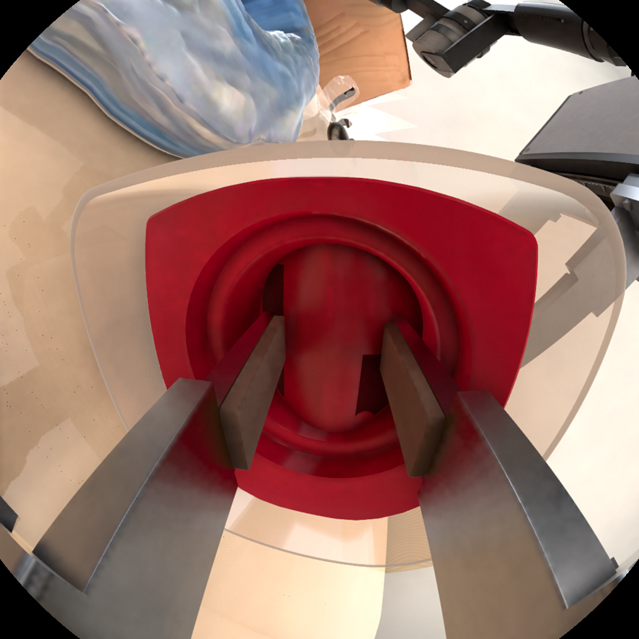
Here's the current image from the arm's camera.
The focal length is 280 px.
Question: Depth difference? the dark cord seen at (337, 100) vs. pixel (298, 218). Reply in plain English.
Answer: That's about 29.6 cm.

Question: Report the depth value at pixel (344, 402). Reply in plain English.
Answer: The camera is 8.7 cm from pixel (344, 402).

Question: Estimate the camera's range to pixel (500, 395). Reply in plain English.
Answer: I'd estimate 5.3 cm.

Question: How far away from the viewer does pixel (458, 332) sit? Reply in plain English.
Answer: About 6.3 cm from the camera.

Question: what is distance of pixel (297, 430) to the camera
Reply in plain English.
Answer: Maybe 9.0 cm.

Question: Not the pixel distance, the real one: how far is pixel (500, 395) from the dark cord seen at (337, 100)? Reply in plain English.
Answer: I get 49.2 cm.

